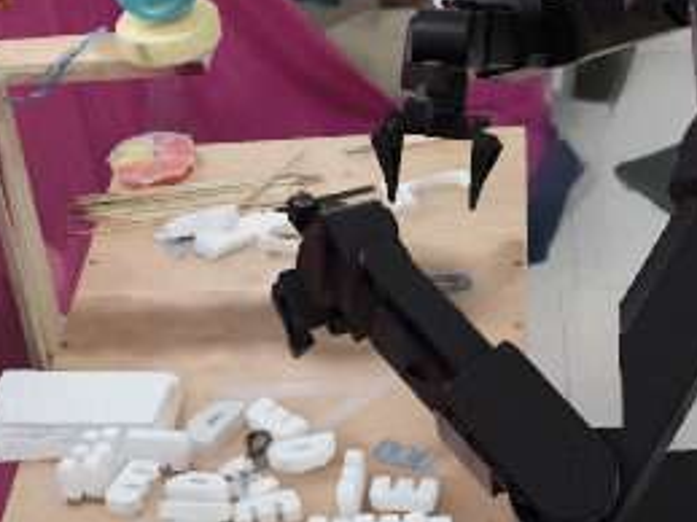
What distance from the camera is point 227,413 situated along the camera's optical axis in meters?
2.041

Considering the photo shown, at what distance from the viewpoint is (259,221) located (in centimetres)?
234.4

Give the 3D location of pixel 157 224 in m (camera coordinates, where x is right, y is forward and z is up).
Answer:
(-0.228, 2.391, 0.044)

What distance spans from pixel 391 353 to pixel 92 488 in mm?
399

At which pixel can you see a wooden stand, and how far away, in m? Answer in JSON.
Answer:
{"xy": [17, 227], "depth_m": 2.099}

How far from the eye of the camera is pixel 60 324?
2.227m

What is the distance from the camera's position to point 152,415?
6.592ft

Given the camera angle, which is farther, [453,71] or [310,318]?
[453,71]

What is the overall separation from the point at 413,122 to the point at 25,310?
469 millimetres

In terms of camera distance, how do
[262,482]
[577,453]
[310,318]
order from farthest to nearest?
[262,482], [310,318], [577,453]

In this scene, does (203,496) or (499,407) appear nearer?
(499,407)

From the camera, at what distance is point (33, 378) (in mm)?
2090

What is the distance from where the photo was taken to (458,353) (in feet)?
5.489

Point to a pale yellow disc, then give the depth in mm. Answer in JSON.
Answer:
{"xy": [130, 30], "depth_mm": 1966}

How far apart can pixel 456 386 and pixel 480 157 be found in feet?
1.572

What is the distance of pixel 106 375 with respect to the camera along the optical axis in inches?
81.81

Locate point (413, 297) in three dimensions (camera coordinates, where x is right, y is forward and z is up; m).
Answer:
(0.055, 1.701, -0.031)

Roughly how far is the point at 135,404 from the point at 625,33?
68.0 cm

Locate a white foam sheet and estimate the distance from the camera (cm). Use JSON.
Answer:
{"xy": [39, 396], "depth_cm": 206.0}

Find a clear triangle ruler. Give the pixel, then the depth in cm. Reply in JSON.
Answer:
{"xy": [370, 391], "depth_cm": 206.3}

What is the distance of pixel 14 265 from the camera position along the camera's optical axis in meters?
2.104
